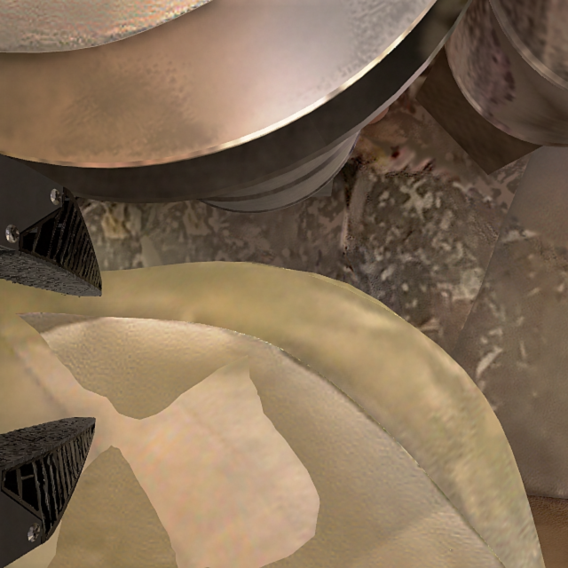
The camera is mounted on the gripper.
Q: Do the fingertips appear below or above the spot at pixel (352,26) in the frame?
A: In the frame, the fingertips are below the spot at pixel (352,26).
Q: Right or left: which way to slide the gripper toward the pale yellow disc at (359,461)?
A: Hmm, right.
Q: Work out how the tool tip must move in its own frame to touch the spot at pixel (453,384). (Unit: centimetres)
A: In the end effector's own frame, reaching the spot at pixel (453,384) takes a move of 14.9 centimetres to the right, 1.2 centimetres down and 2.8 centimetres forward.
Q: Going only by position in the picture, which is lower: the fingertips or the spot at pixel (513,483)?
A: In the picture, the spot at pixel (513,483) appears lower than the fingertips.
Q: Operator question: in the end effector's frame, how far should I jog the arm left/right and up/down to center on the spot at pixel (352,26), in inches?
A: The sideways and vertical offset from the gripper's axis to the spot at pixel (352,26) is 4.3 inches to the right and 5.9 inches up.
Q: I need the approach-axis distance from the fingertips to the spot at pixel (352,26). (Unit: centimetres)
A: 1.8 centimetres from the fingertips.
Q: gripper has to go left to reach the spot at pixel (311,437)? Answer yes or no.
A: No.
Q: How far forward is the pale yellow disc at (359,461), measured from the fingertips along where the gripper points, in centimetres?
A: That'd be 1.0 centimetres.
